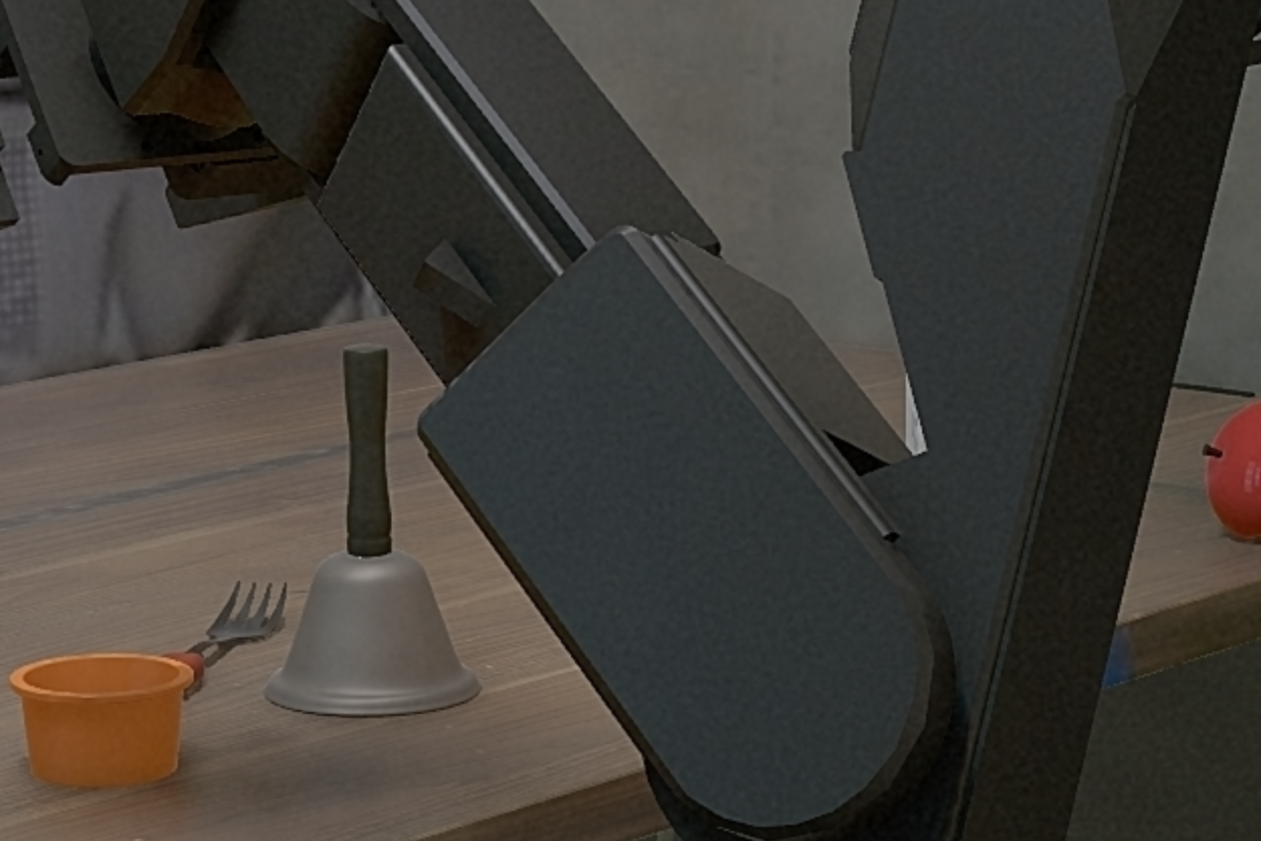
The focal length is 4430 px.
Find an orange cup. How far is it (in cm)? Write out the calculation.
Pixel: (130, 696)
Edges: (24, 719), (181, 719)
Span in pixels = 181 - 24 = 157 px
Actual span ≈ 5.2 cm
Distance = focal length × actual span / span in pixels = 4430 × 5.2 / 157 = 146.7 cm
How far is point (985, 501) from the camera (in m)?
1.089
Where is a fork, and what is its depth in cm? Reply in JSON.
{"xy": [245, 634], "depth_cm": 166.9}
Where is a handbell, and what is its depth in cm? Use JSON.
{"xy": [335, 662], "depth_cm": 155.4}
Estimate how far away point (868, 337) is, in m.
2.322
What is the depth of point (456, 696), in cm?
155.9
